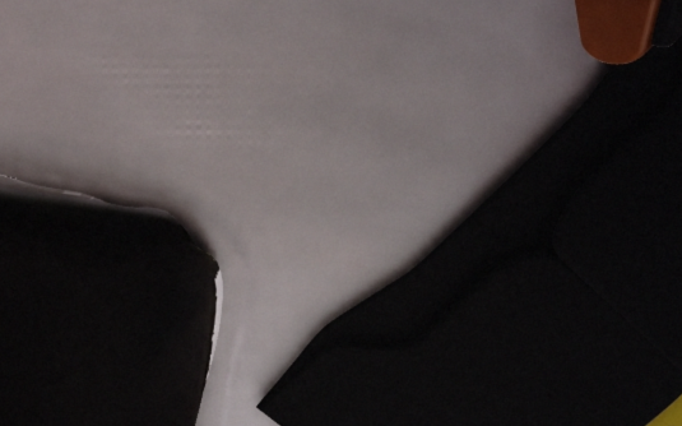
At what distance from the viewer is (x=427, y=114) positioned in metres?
0.126

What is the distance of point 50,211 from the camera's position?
129mm

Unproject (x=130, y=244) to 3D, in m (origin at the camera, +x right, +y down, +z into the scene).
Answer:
(-0.089, 0.013, 0.127)

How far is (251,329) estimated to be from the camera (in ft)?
0.509

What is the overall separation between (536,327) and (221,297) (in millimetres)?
138

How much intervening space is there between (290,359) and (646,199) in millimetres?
161

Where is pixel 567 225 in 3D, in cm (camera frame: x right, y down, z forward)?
(8.4, 0.4, 12.4)

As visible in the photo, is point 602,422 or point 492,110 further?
point 602,422

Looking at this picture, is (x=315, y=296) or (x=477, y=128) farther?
(x=315, y=296)

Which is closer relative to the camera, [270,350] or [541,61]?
[541,61]

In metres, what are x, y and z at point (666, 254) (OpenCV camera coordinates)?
(0.120, 0.015, 0.126)

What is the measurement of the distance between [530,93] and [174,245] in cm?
15.6

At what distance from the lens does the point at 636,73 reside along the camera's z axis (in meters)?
0.116

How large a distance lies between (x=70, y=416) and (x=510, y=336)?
19.5cm

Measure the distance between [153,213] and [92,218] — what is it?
2.5 centimetres

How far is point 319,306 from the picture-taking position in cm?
15.0

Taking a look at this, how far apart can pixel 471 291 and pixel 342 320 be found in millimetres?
57

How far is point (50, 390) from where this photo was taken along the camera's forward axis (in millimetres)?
134

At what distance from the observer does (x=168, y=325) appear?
0.452 feet

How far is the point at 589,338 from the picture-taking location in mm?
137

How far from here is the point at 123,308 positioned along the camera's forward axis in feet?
0.423
